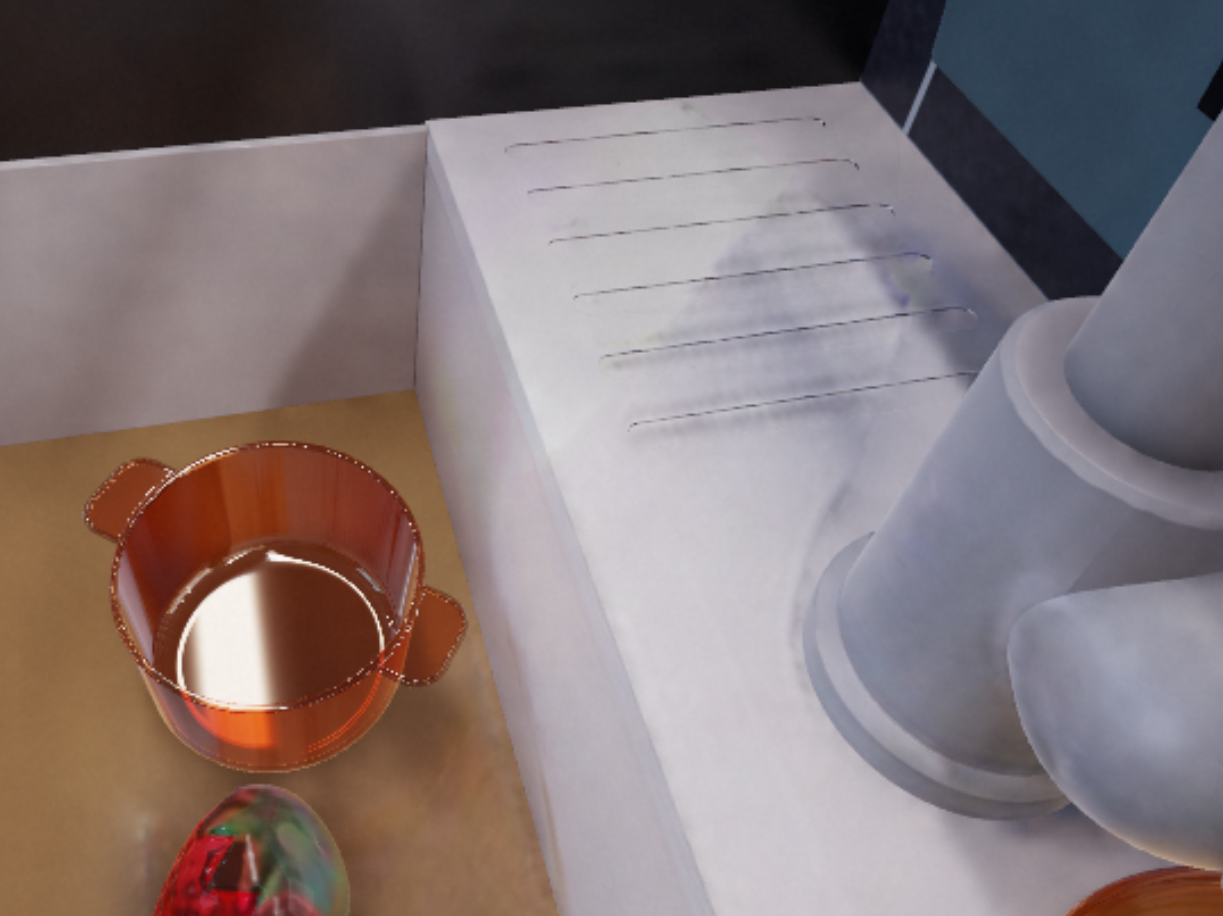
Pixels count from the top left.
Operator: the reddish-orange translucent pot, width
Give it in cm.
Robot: About 7.1 cm
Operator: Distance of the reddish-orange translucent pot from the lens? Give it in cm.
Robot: About 28.8 cm
